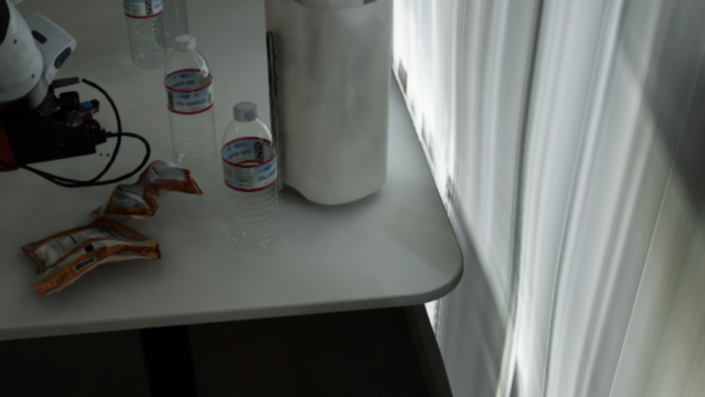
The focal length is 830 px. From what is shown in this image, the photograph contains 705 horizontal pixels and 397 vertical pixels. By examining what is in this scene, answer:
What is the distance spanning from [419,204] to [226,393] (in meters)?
0.892

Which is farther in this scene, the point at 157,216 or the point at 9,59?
the point at 157,216

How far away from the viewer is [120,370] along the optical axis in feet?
6.163

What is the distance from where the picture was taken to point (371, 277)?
1.002m

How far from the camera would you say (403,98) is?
1383 millimetres

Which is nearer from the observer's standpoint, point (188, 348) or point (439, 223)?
point (439, 223)

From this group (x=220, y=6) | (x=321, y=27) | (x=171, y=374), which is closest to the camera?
(x=321, y=27)

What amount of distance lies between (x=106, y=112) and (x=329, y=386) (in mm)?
830

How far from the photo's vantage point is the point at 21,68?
2.950ft

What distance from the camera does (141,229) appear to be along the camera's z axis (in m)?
1.077

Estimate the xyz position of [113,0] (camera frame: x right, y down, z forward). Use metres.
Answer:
(-0.497, -0.411, 1.727)

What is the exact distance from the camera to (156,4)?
1.400 meters

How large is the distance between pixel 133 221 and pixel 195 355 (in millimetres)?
898

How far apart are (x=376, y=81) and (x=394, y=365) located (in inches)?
40.22

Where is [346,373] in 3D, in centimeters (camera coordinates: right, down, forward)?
(-1.3, 39.5, 187.9)

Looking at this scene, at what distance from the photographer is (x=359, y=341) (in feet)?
6.444

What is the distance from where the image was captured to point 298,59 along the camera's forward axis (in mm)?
1003
